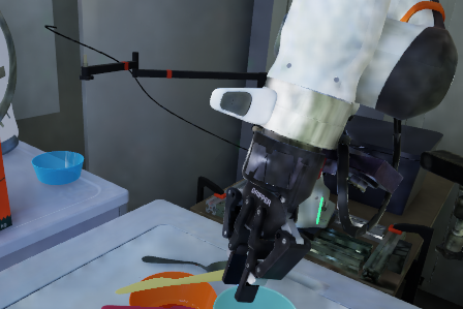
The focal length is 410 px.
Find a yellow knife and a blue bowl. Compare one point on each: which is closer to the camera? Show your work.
Yellow knife: at (122, 290), depth ≈ 55.6 cm
Blue bowl: at (65, 163), depth ≈ 103.7 cm
Depths: 55.6 < 103.7
Closer: yellow knife
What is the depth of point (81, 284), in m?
0.640
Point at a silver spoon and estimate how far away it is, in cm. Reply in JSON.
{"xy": [146, 259], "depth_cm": 70.7}
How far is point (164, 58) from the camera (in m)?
2.166
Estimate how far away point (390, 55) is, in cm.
41.0
